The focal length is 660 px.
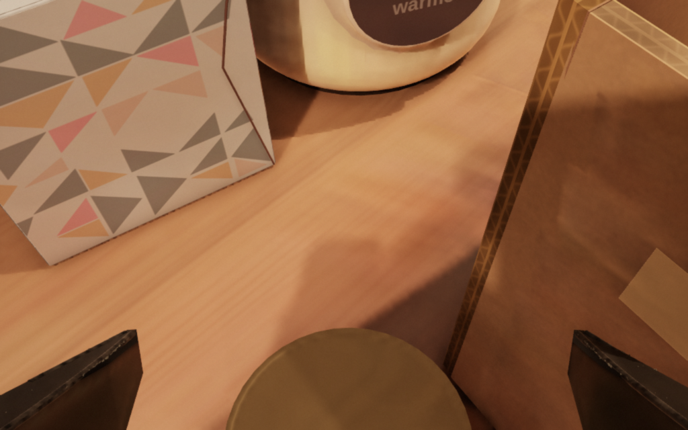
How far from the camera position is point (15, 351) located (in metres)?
0.27

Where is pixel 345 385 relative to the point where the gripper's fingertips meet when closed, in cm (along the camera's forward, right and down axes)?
(5.4, -0.2, 2.0)

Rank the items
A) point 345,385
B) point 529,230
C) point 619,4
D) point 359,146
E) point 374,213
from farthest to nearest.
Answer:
1. point 359,146
2. point 374,213
3. point 345,385
4. point 529,230
5. point 619,4

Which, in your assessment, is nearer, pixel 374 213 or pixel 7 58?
pixel 7 58

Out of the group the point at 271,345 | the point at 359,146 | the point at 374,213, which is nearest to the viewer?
the point at 271,345

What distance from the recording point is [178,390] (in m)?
0.26

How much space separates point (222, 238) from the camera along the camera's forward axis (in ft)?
0.96

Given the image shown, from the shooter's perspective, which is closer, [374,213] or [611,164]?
[611,164]

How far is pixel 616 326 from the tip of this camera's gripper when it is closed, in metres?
0.06

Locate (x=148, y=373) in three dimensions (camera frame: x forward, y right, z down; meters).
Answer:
(0.259, -0.077, 0.062)

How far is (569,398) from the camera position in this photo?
0.603ft

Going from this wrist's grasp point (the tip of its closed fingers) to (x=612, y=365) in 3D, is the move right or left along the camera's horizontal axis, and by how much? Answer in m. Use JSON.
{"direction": "right", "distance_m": 0.044}

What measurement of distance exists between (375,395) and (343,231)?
0.382 ft

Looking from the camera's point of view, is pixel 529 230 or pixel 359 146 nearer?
pixel 529 230

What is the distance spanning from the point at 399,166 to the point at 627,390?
0.698ft

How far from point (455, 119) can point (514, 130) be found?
2.9 centimetres

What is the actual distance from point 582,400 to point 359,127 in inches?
8.66

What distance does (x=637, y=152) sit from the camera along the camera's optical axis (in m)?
0.12

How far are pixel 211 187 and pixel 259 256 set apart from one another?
1.65 inches

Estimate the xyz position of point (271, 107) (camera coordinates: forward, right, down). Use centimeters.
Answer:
(33.6, -3.7, -5.5)

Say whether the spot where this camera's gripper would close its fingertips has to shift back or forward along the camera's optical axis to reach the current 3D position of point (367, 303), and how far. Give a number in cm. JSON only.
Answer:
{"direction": "forward", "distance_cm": 14.0}

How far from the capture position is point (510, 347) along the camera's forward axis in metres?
0.20

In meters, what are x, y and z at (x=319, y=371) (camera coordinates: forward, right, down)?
(0.190, -0.007, 0.045)

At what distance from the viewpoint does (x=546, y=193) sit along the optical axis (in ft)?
0.47

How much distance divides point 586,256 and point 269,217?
17.8 cm

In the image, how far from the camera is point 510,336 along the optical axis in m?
0.19

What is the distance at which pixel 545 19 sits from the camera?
1.206 ft
